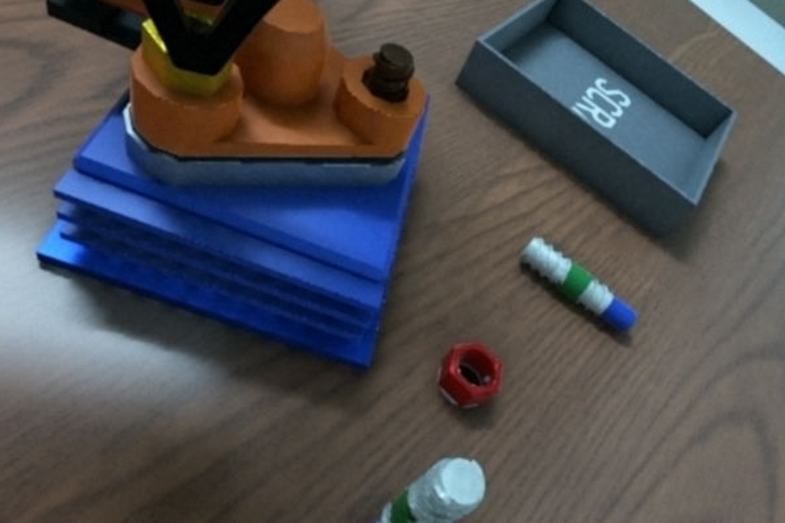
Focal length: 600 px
1. How much jaw opening does the locknut at (478, 358) require?
approx. 3.4 cm
2. Which of these two is further from the camera: the scrap bin, the locknut at (478, 358)?
the scrap bin
3. Length of the straight line joining the locknut at (478, 358) and the stud at (407, 519)?
approx. 12.5 cm
